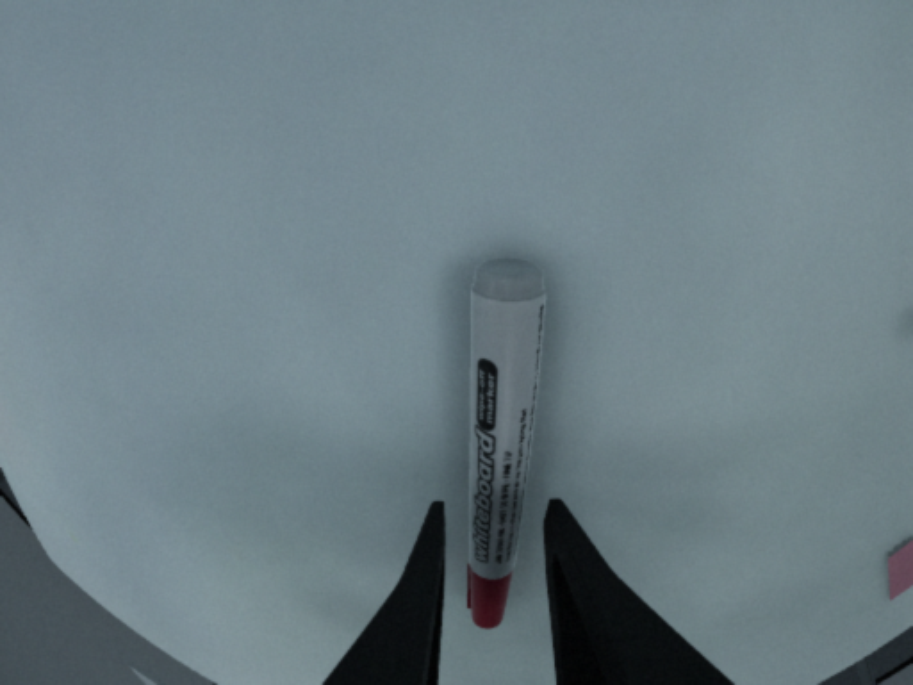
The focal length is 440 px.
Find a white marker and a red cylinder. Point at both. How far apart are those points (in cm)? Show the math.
White marker: pixel (493, 420), depth ≈ 10.1 cm
Red cylinder: pixel (494, 594), depth ≈ 13.9 cm
Difference in the image plane ≈ 7.2 cm
Depth difference = 13.9 - 10.1 = 3.8 cm
Distance = √(difference in the image plane² + depth difference²) = √(7.2² + 3.8²) = 8.1 cm
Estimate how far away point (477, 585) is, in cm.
13.9
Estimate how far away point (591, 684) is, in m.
0.086
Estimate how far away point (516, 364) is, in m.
0.093
